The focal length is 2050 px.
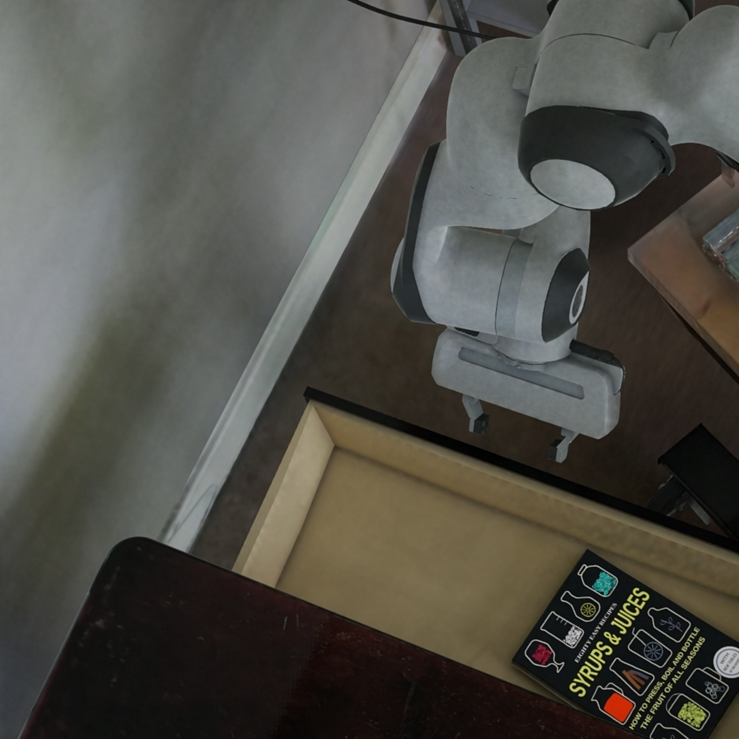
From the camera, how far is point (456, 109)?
1.657m

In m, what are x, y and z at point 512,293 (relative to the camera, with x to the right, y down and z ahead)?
(0.134, -0.072, 1.919)

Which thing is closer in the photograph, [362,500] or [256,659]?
[256,659]

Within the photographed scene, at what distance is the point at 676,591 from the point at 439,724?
412 mm

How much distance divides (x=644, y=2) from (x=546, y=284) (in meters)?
0.398

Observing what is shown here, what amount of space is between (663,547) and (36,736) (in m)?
0.671

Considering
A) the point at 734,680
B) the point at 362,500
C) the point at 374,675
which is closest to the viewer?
the point at 374,675

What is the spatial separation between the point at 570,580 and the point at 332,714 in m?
0.384

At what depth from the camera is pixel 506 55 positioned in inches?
64.61

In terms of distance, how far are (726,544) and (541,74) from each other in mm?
693

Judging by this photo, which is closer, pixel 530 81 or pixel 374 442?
pixel 530 81

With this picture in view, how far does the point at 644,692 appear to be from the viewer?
7.081 ft

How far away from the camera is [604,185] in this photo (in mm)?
1546

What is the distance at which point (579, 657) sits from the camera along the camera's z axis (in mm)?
2181

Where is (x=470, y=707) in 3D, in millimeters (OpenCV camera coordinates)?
(95, 317, 1920)

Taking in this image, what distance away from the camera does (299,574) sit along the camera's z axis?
2.297m

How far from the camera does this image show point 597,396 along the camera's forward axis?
2050mm

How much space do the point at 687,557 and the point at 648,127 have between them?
2.401 ft

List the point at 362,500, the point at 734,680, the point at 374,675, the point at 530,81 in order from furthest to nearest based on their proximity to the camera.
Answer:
1. the point at 362,500
2. the point at 734,680
3. the point at 374,675
4. the point at 530,81

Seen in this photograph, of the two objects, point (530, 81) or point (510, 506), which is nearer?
point (530, 81)

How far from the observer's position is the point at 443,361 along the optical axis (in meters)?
2.125

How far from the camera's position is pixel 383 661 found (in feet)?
6.398

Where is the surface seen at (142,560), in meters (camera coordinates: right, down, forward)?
(-0.224, 0.189, 2.027)
